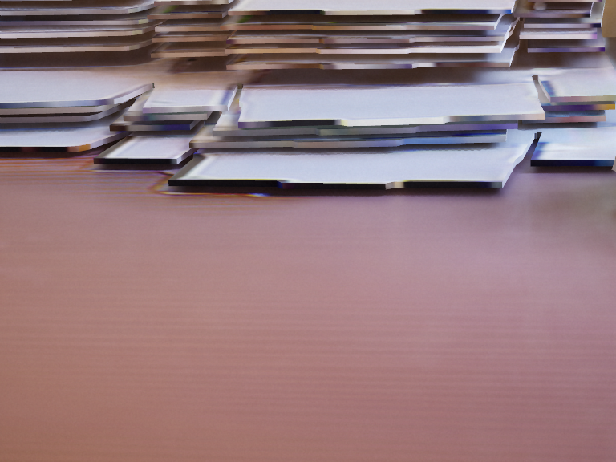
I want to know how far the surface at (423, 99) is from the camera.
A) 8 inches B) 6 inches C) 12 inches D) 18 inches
D) 18 inches
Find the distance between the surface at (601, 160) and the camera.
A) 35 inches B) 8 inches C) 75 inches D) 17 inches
D) 17 inches
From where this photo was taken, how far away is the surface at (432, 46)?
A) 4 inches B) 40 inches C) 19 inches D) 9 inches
C) 19 inches
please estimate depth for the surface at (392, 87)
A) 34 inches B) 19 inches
B) 19 inches
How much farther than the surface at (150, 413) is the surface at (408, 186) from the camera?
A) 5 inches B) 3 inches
A) 5 inches
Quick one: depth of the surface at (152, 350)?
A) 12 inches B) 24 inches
A) 12 inches
